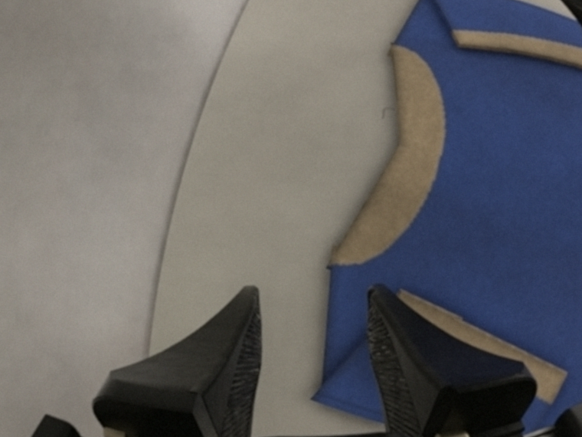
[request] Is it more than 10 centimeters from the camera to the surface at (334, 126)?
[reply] yes
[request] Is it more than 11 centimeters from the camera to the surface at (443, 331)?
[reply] no
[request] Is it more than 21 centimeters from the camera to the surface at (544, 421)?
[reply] no
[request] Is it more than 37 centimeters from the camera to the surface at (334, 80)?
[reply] no
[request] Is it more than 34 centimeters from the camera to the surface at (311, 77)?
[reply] no
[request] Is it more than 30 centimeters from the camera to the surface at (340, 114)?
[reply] no
